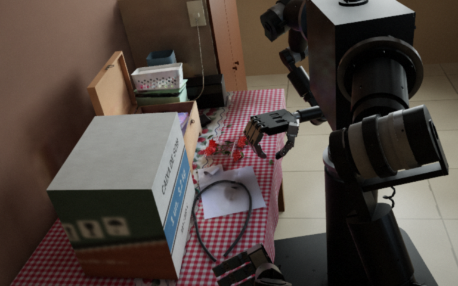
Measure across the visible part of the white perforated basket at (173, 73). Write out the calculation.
Real size ≈ 21.9 cm
Opposite edges: (133, 81), (183, 75)
Size in pixels = sqrt((183 - 133)^2 + (81 - 75)^2) = 50 px
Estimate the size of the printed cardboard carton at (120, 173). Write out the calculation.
Real size ≈ 50.8 cm
Opposite edges: (120, 115), (120, 277)
Size in pixels = 277 - 115 = 162 px
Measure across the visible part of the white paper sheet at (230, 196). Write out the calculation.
Real size ≈ 16.4 cm
Opposite edges: (202, 203), (247, 193)
Size in pixels = sqrt((247 - 202)^2 + (203 - 193)^2) = 46 px
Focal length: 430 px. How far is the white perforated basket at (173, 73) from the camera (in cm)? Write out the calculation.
Distance = focal length * real size / size in pixels = 430 * 21.9 / 50 = 188.3 cm
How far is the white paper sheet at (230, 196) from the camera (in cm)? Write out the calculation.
Distance = focal length * real size / size in pixels = 430 * 16.4 / 46 = 153.3 cm
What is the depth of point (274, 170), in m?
1.617
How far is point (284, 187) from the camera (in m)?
2.694
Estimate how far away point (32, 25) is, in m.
1.458
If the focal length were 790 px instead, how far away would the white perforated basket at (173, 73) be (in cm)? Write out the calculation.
Distance = focal length * real size / size in pixels = 790 * 21.9 / 50 = 346.0 cm
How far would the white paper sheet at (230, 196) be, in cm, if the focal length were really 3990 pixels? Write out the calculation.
Distance = focal length * real size / size in pixels = 3990 * 16.4 / 46 = 1422.5 cm
